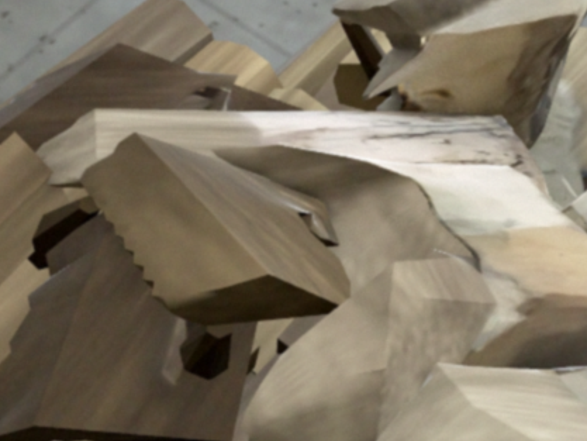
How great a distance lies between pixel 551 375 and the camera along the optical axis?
0.85 metres

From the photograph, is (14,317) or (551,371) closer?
(551,371)

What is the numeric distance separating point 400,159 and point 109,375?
412 mm

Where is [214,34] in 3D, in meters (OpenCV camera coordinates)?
(-0.151, -0.355, 2.218)

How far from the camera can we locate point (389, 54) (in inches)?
53.31

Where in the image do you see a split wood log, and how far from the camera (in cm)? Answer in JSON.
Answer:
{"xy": [525, 9], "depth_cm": 126.4}

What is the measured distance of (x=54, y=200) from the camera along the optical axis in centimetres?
127.4

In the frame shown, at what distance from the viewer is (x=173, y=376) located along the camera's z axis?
3.476 ft

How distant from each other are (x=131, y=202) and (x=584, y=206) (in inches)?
17.96

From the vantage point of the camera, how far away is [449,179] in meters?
1.17

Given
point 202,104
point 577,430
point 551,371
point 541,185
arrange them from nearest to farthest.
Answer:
point 577,430, point 551,371, point 541,185, point 202,104

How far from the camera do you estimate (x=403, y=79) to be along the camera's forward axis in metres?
1.34

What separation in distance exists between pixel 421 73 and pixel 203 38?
0.42 meters

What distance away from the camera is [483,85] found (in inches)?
53.46

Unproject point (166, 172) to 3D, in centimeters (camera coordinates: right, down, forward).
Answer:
(-12.3, -4.7, 113.1)

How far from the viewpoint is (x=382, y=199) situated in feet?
3.77

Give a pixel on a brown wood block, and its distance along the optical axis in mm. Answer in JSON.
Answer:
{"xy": [252, 238], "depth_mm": 1031}

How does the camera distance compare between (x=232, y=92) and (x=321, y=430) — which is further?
(x=232, y=92)

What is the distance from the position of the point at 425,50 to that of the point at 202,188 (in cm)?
33.5
